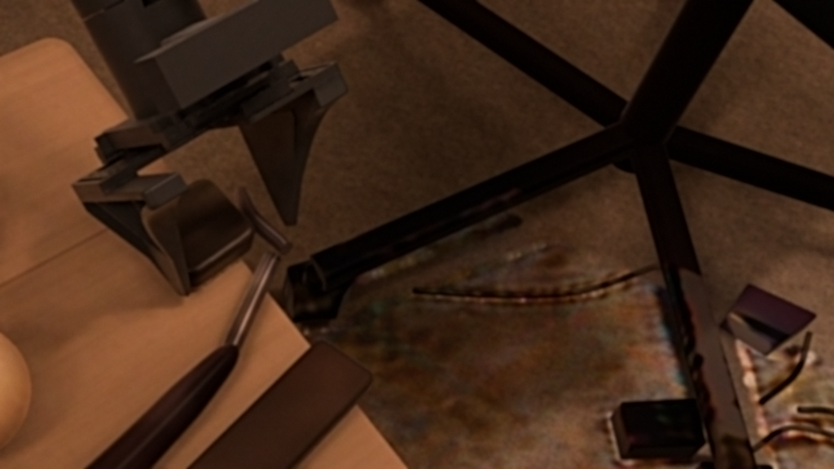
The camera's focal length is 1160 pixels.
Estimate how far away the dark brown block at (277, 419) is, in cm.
59.5
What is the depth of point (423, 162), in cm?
131.9
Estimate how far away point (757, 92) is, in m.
1.494
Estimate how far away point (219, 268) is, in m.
0.657
